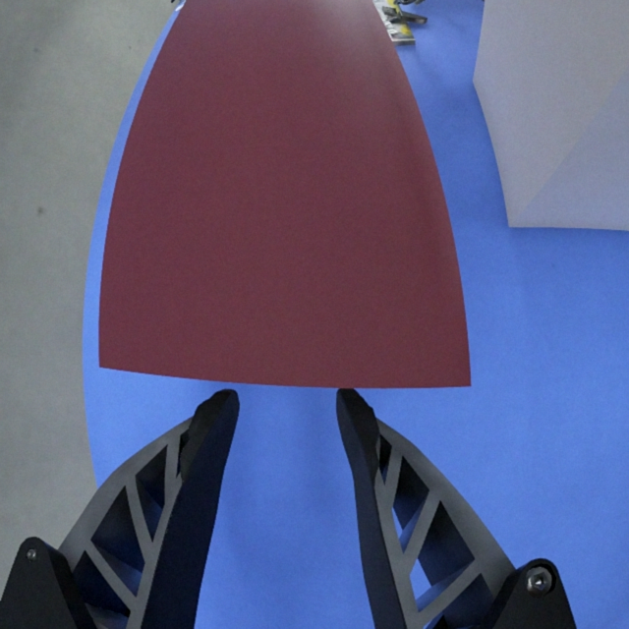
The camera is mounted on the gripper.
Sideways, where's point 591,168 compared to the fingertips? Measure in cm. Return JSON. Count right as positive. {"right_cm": 11.9}
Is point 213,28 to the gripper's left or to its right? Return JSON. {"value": "left"}
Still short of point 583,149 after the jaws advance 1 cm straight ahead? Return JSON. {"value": true}
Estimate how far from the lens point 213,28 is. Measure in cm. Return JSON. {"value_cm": 7.8}
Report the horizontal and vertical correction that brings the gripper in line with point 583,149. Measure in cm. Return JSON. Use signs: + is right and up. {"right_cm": 10.4, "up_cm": 8.6}
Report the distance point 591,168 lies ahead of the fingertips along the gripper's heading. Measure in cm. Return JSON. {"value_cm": 3.4}
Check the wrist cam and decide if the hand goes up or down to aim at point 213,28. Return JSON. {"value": "up"}
